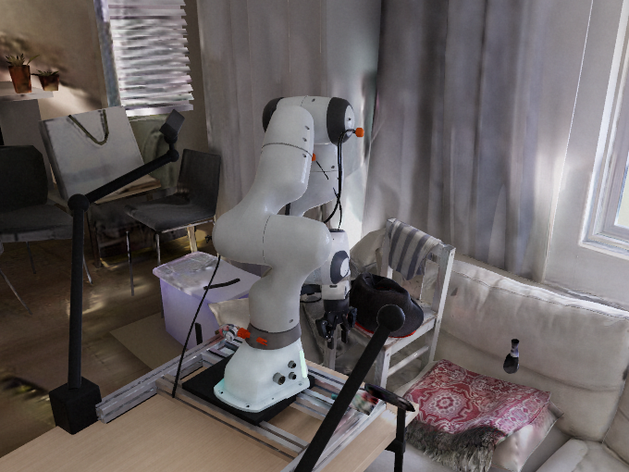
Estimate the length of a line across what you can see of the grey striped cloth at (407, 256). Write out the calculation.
Real size ≈ 16.0 cm
Endpoints: (400, 273), (420, 231)
Apparent size = √((420 - 400)² + (273 - 231)²) = 47 px
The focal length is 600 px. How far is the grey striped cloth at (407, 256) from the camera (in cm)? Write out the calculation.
Distance from the camera = focal length · real size / apparent size = 600 · 16.0 / 47 = 204.3 cm
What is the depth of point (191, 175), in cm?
339.7
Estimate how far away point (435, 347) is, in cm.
208.1
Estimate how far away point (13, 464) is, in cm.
119.1
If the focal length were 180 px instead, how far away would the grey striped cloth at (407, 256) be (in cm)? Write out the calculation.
Distance from the camera = focal length · real size / apparent size = 180 · 16.0 / 47 = 61.3 cm
